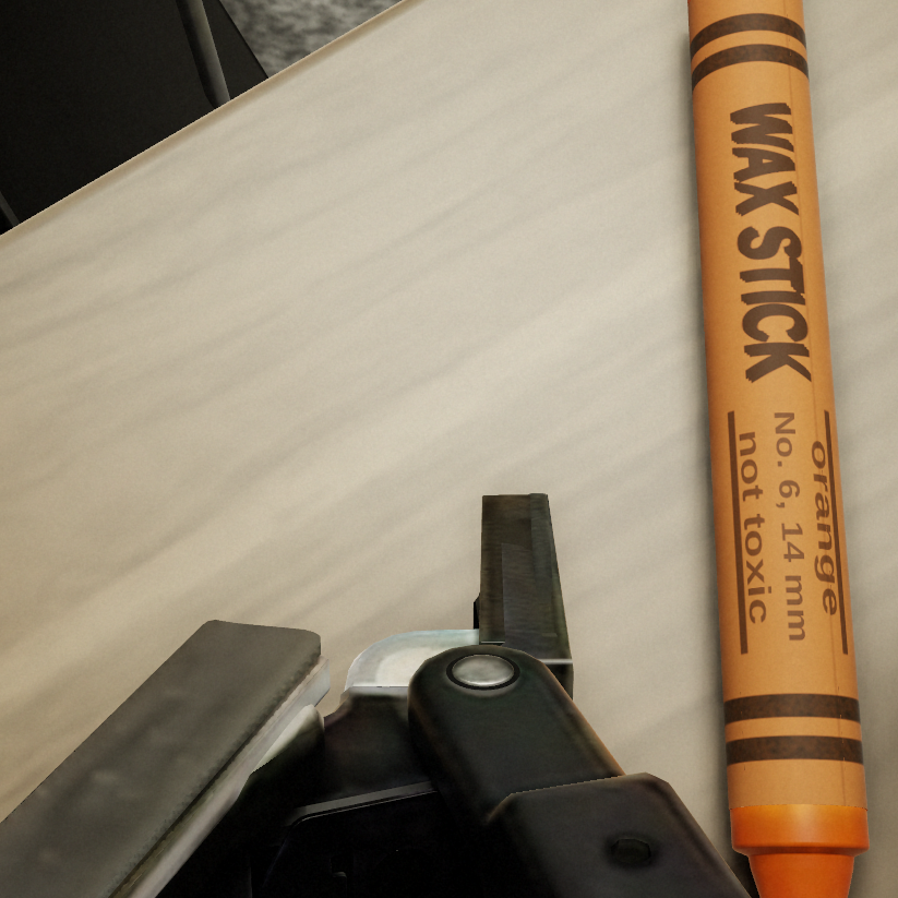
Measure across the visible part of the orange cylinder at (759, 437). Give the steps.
Physical size ≈ 1.4 cm
Edges: (710, 441), (836, 431)
Size in pixels = √((836 - 710)² + (441 - 431)²) = 126 px
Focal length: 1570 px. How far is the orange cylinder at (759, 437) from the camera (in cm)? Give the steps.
Distance = focal length · physical size / size in pixels = 1570 · 1.4 / 126 = 17.4 cm
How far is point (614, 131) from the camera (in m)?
0.207
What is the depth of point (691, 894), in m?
0.090
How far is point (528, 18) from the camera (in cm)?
21.4
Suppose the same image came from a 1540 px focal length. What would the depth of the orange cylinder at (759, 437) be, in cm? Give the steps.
Distance = focal length · physical size / size in pixels = 1540 · 1.4 / 126 = 17.1 cm
